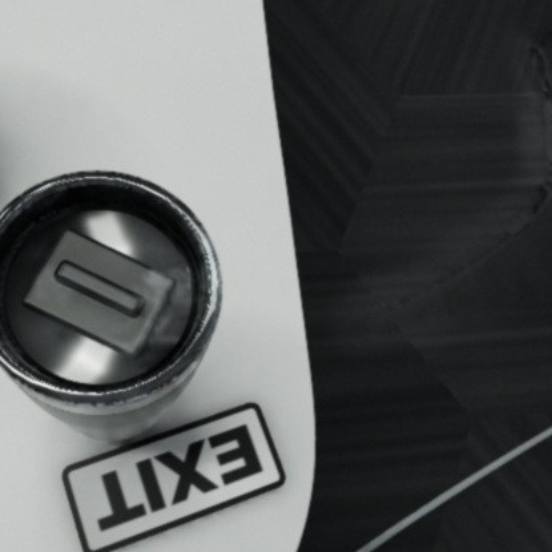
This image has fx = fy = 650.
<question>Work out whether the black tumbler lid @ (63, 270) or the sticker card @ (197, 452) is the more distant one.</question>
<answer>The sticker card.</answer>
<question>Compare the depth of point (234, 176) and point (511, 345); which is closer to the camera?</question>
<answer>Point (234, 176).</answer>
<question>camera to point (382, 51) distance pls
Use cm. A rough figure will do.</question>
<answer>Approx. 132 centimeters.</answer>
